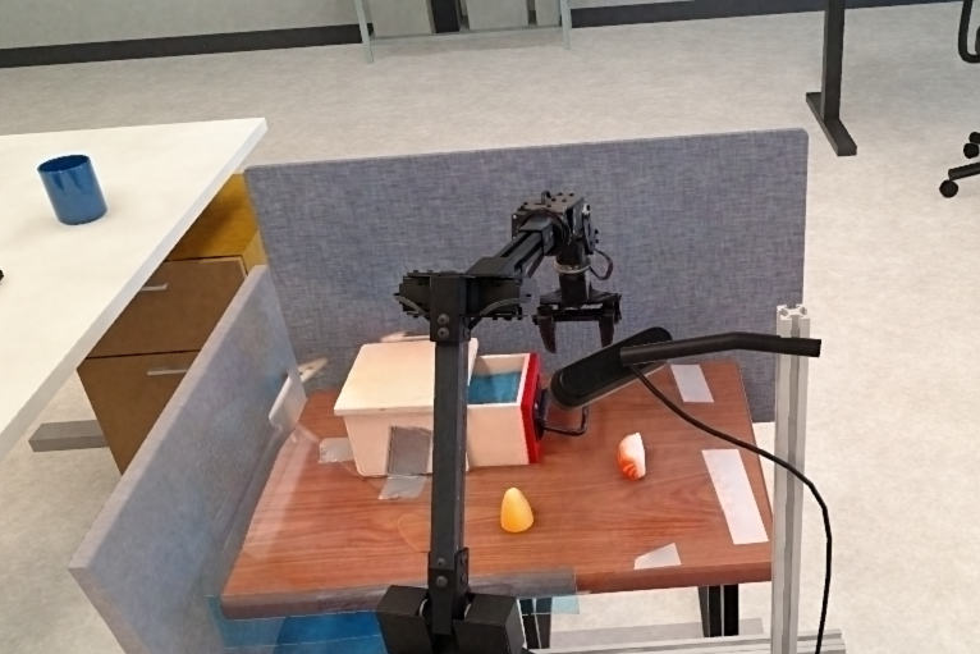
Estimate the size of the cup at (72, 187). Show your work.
Physical size: about 12.4 cm
Edge pixels: (60, 156), (86, 223)
Size in the image = sqrt((86 - 60)^2 + (223 - 156)^2) = 72 px
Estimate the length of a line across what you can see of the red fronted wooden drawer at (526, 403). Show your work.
Physical size: about 13.7 cm
Edge pixels: (525, 353), (529, 463)
Size in the image = sqrt((529 - 525)^2 + (463 - 353)^2) = 110 px
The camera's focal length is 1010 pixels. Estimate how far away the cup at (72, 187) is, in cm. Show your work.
Depth = focal length * physical size / size in the image = 1010 * 12.4 / 72 = 173.9 cm
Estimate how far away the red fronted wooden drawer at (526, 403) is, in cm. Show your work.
Depth = focal length * physical size / size in the image = 1010 * 13.7 / 110 = 125.8 cm
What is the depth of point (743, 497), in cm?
110.3
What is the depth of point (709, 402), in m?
1.26
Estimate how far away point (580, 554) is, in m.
1.04
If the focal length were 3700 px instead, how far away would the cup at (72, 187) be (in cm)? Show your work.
Depth = focal length * physical size / size in the image = 3700 * 12.4 / 72 = 637.2 cm
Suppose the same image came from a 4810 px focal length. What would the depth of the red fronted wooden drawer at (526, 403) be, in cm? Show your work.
Depth = focal length * physical size / size in the image = 4810 * 13.7 / 110 = 599.1 cm
